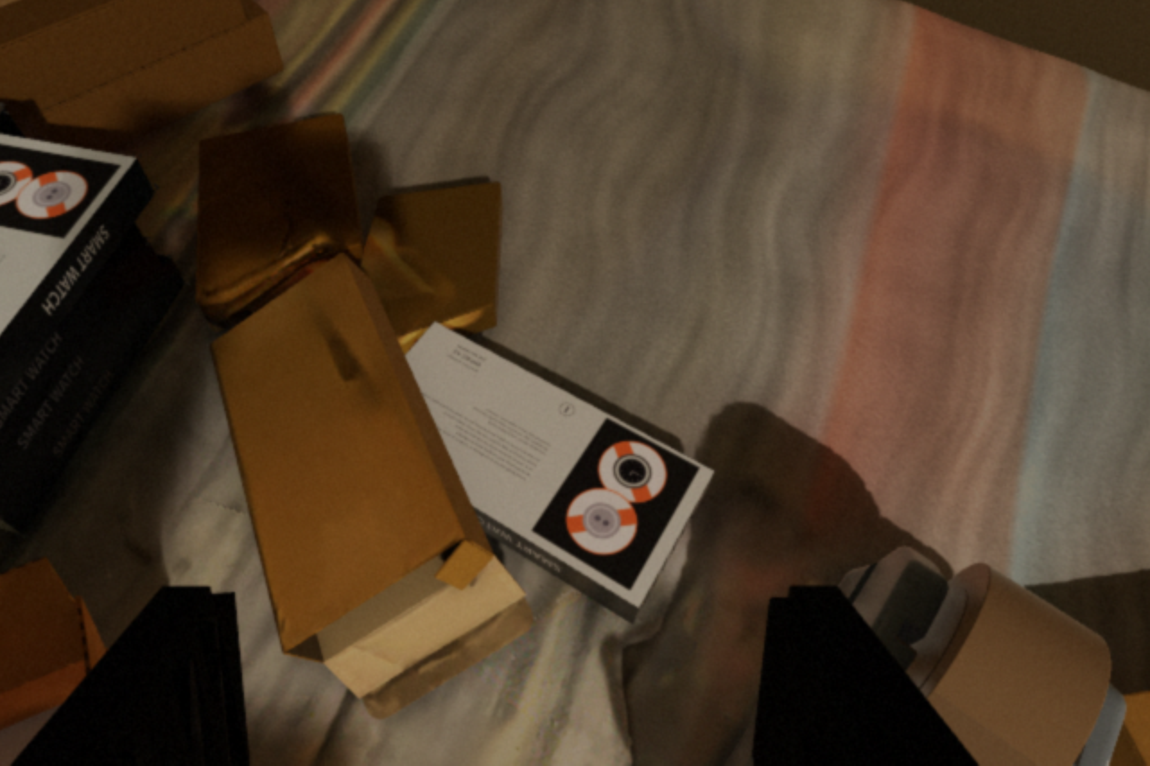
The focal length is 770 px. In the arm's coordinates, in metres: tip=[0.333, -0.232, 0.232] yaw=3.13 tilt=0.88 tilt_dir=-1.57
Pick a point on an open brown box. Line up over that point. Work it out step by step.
Open brown box: at (377, 549)
Where the gripper would land: below the image
Gap right in the image ≈ -0.065 m
Gap up in the image ≈ 0.109 m
Image right, in the arm's axes = (cos(yaw), sin(yaw)) = (cos(3.13), sin(3.13)) = (-1.000, 0.012)
Image up, in the arm's axes = (-sin(yaw), cos(yaw)) = (-0.012, -1.000)
Move = gap right * image right + gap up * image up = -0.065 * (-1.000, 0.012) + 0.109 * (-0.012, -1.000) = (0.064, -0.110) m
New position = tip + move = (0.333, -0.232) + (0.064, -0.110) = (0.397, -0.342) m
Distance to move = sqrt(0.064^2 + (-0.110)^2) = 0.127 m
Lined up before the move (within 0.02 m)? 0.127 >= 0.02, so no
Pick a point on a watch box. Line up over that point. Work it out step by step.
Watch box: at (625, 503)
Where the gripper would land: below the image
Gap right in the image ≈ 0.062 m
Gap up in the image ≈ 0.154 m
Image right, in the arm's axes = (cos(yaw), sin(yaw)) = (cos(3.13), sin(3.13)) = (-1.000, 0.012)
Image up, in the arm's axes = (-sin(yaw), cos(yaw)) = (-0.012, -1.000)
Move = gap right * image right + gap up * image up = 0.062 * (-1.000, 0.012) + 0.154 * (-0.012, -1.000) = (-0.064, -0.153) m
New position = tip + move = (0.333, -0.232) + (-0.064, -0.153) = (0.269, -0.385) m
Distance to move = sqrt((-0.064)^2 + (-0.153)^2) = 0.166 m
Lined up before the move (within 0.02 m)? 0.166 >= 0.02, so no
